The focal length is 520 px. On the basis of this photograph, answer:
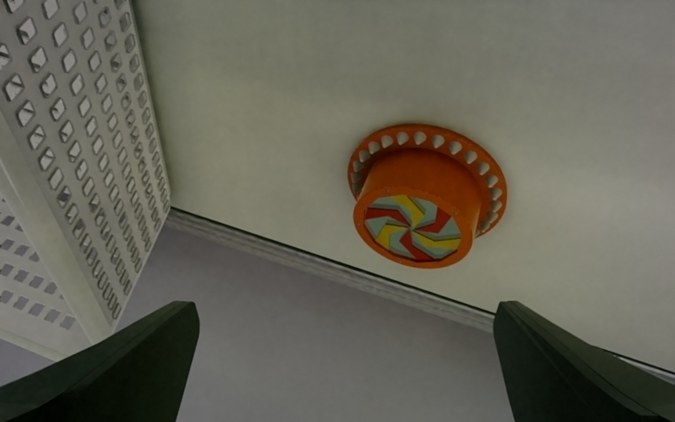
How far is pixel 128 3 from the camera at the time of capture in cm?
23.3

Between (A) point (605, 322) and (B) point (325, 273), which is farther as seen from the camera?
(B) point (325, 273)

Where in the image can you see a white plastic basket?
(94, 185)

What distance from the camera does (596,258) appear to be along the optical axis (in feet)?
0.841

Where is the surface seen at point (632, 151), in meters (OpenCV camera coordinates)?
(0.118, -0.024, 0.207)

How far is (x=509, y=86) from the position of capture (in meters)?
0.204

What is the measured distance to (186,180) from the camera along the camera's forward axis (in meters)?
0.326

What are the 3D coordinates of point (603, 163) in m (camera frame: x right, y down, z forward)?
(0.111, -0.020, 0.216)

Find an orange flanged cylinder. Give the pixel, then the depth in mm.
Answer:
[414,175], 225 mm

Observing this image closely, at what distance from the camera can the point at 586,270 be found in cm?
26.5

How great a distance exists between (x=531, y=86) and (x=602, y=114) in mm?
29

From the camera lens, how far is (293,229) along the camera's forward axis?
326 millimetres

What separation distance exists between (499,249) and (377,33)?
0.441 feet

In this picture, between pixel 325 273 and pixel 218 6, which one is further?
pixel 325 273

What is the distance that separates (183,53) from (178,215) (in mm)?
163

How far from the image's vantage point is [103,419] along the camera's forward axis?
95mm

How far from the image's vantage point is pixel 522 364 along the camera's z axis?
125 mm

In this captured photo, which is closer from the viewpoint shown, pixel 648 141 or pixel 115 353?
pixel 115 353

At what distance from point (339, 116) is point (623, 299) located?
178 millimetres
